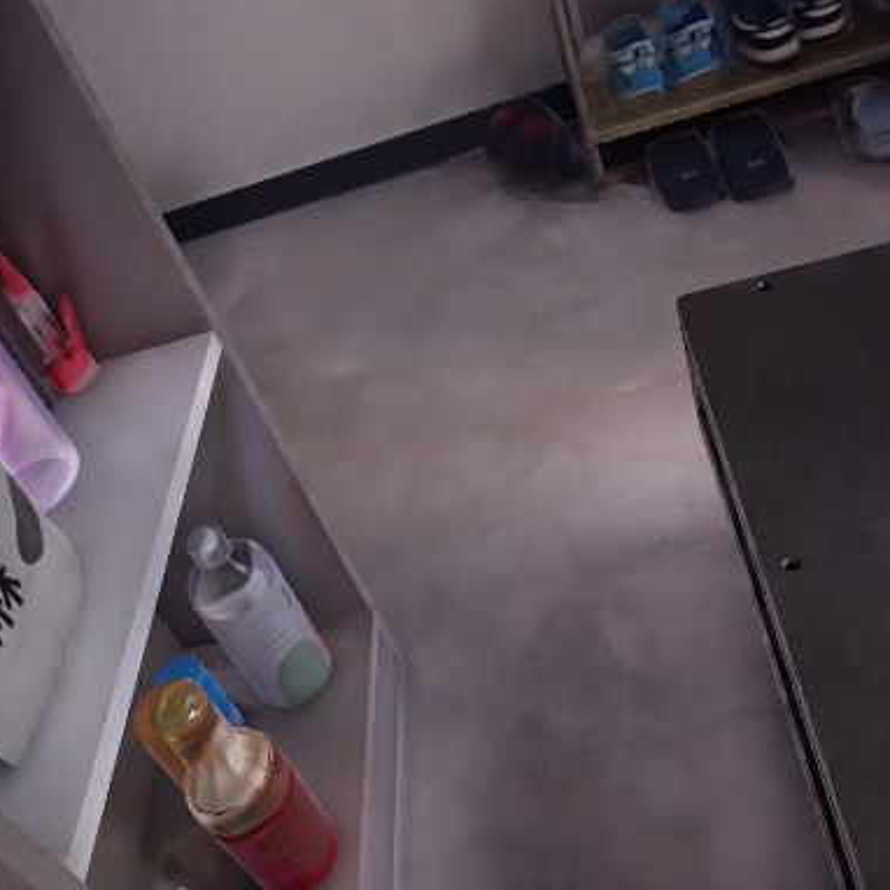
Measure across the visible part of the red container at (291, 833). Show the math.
Real span: about 7.8 cm
Edge pixels: (247, 872), (321, 807)
Span in the image = sqrt((321 - 247)^2 + (872 - 807)^2) = 98 px
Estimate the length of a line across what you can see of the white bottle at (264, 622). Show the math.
Real span: about 8.2 cm
Edge pixels: (224, 649), (298, 600)
Span in the image = sqrt((298 - 224)^2 + (649 - 600)^2) = 89 px
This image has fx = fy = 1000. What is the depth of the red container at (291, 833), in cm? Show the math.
Depth = focal length * real span / span in the image = 1000 * 7.8 / 98 = 79.6 cm
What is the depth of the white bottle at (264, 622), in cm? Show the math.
Depth = focal length * real span / span in the image = 1000 * 8.2 / 89 = 92.1 cm
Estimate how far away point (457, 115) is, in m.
1.894
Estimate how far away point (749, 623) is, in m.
0.984
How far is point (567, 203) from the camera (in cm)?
166.4
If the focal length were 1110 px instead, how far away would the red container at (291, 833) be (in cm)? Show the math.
Depth = focal length * real span / span in the image = 1110 * 7.8 / 98 = 88.3 cm
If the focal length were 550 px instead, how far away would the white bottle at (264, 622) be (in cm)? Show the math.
Depth = focal length * real span / span in the image = 550 * 8.2 / 89 = 50.7 cm
